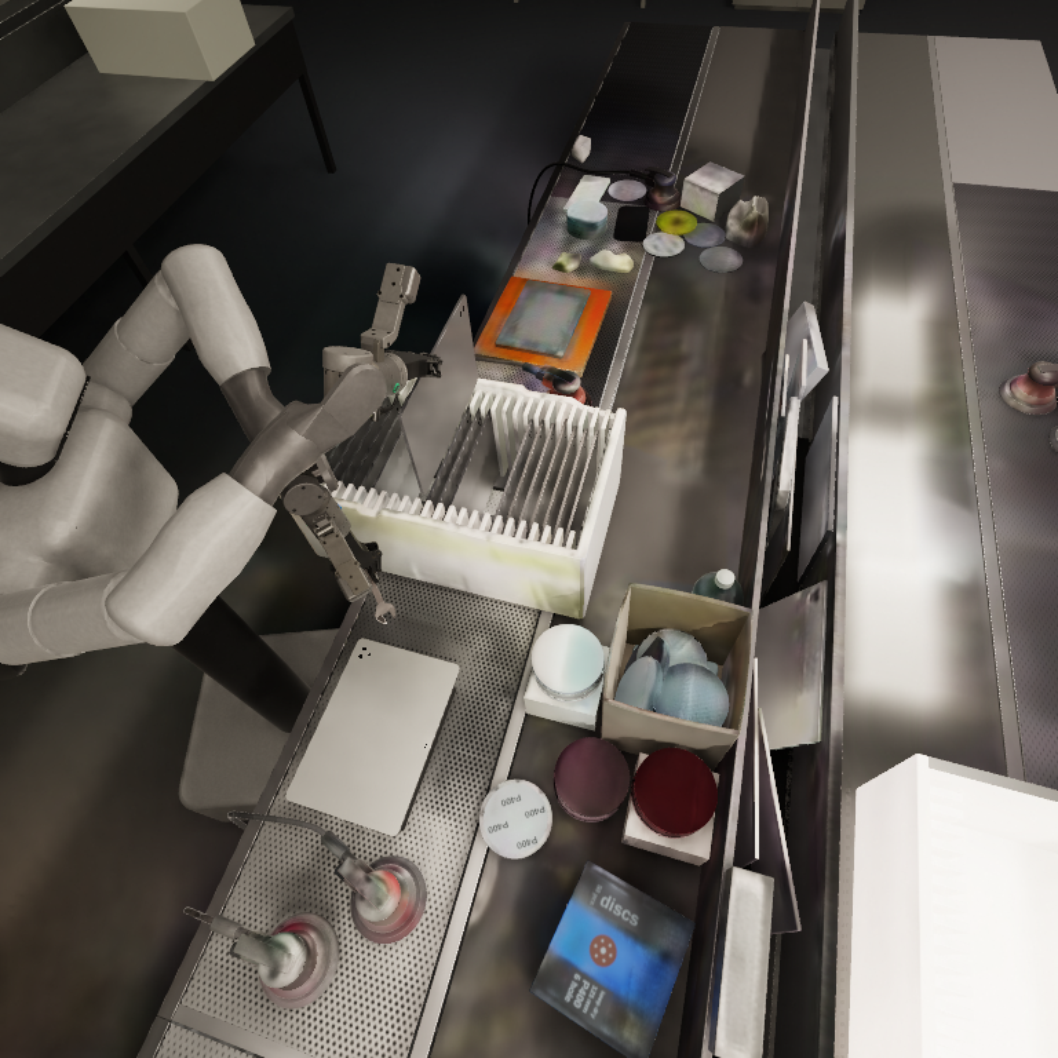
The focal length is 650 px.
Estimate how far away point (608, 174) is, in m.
2.14
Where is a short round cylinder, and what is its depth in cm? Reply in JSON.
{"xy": [591, 221], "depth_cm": 194.9}
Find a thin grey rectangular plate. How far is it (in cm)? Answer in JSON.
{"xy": [444, 400], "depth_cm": 111.3}
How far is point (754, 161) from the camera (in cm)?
217.5
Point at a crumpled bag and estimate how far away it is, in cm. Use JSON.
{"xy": [744, 216], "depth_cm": 194.0}
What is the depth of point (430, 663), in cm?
116.5
